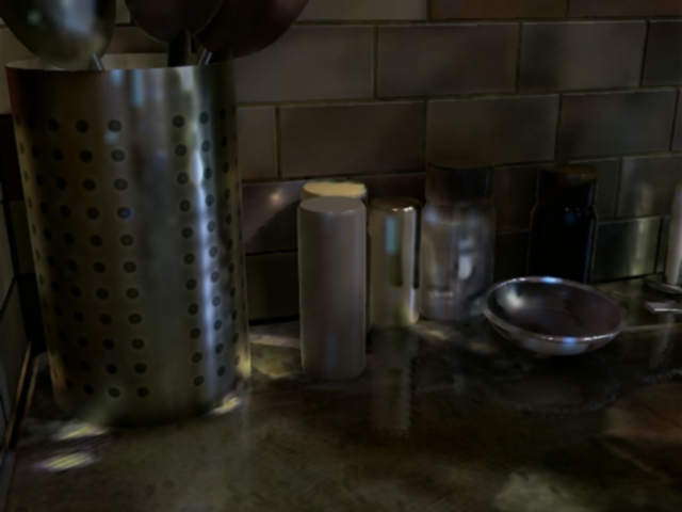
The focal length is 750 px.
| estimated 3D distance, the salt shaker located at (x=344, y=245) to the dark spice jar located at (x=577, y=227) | 18.7 cm |
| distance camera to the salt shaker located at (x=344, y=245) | 40.4 cm |
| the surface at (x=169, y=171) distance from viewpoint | 35.1 cm |
